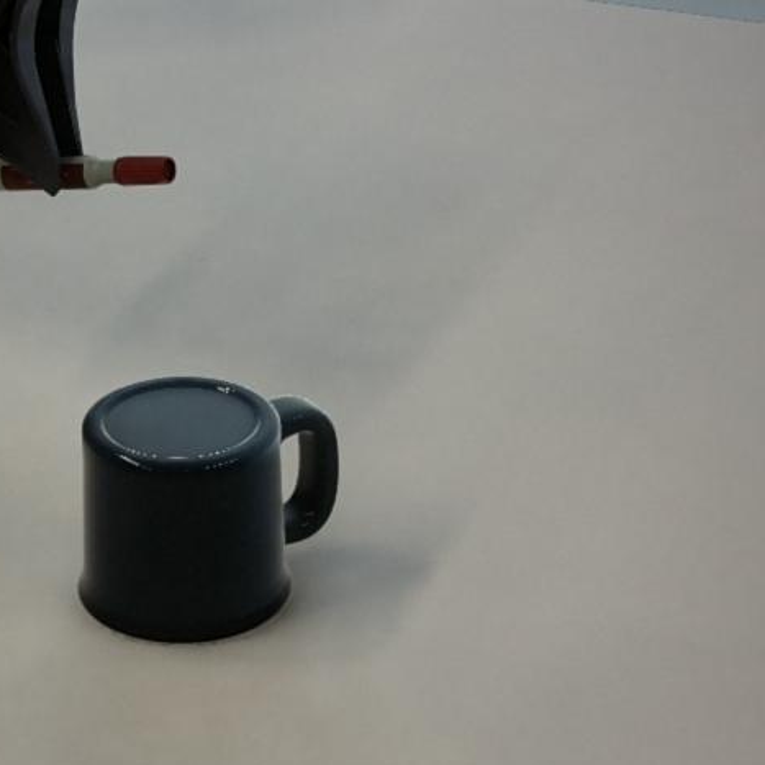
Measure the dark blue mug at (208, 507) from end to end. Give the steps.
True span ≈ 13.0 cm
Edge pixels: (204, 642), (212, 378)
Span in pixels = √((212 - 204)² + (642 - 378)²) = 264 px
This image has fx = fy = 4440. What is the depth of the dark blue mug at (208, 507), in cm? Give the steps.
Depth = focal length · true span / span in pixels = 4440 · 13.0 / 264 = 218.6 cm
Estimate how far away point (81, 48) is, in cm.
274.8
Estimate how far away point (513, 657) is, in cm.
209.5
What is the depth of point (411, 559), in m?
2.180
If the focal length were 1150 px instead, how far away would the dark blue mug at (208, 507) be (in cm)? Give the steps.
Depth = focal length · true span / span in pixels = 1150 · 13.0 / 264 = 56.6 cm
